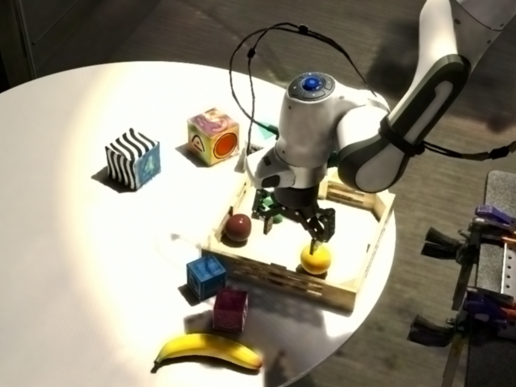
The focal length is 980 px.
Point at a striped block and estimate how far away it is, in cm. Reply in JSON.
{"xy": [125, 156], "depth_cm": 193.5}
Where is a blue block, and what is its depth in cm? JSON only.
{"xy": [207, 274], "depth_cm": 176.3}
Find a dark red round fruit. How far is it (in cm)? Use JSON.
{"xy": [237, 230], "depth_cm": 185.4}
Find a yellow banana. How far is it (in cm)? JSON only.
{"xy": [244, 354], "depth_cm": 167.2}
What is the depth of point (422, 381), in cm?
260.2
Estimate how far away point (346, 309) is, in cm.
178.5
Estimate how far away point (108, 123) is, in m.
2.129
